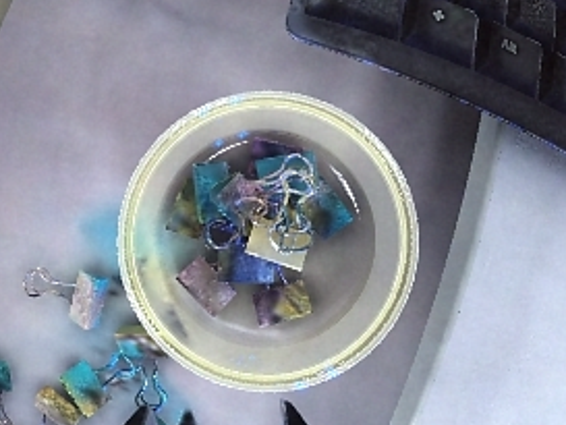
1. The binder clip at 208,210 closer than the point at 401,25?
no
2. Where along the depth axis is the point at 67,382, counting from the camera?
16.7cm
3. Estimate the distance between the camera and the point at 535,17.
11.6cm
4. Which one is more distant from the lens: the point at 361,15 or the point at 200,231?
the point at 200,231
